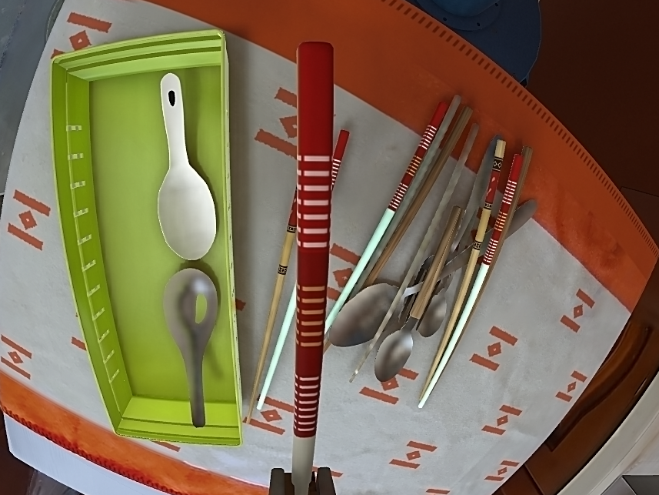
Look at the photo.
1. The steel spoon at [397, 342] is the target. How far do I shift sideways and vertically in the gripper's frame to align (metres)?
0.091 m right; 0.053 m down
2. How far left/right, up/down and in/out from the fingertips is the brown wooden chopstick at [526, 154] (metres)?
0.178 m right; 0.105 m up; 0.155 m forward
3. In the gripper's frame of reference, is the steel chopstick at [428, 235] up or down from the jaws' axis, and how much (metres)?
0.038 m up
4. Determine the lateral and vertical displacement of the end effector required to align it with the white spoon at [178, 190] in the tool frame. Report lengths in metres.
0.076 m left; 0.069 m up
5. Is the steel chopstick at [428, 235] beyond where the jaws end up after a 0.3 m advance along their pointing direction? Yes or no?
no
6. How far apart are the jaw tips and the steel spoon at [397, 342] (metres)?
0.196 m
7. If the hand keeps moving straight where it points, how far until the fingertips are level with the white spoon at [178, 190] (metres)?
0.170 m
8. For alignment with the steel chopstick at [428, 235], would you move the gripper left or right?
right
